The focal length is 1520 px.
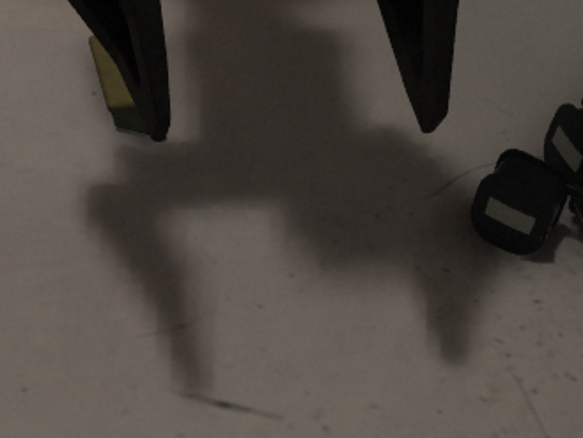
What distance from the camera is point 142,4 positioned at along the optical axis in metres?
0.41

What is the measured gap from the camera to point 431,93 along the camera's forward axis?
444 millimetres

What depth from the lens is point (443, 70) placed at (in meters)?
0.44

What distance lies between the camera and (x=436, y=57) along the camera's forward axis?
44.0 centimetres

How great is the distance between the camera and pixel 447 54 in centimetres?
44.1

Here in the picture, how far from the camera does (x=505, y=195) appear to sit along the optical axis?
0.55m

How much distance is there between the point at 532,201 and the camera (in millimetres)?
544

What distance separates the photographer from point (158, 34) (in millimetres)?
415

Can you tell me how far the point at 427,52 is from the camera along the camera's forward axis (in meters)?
0.45
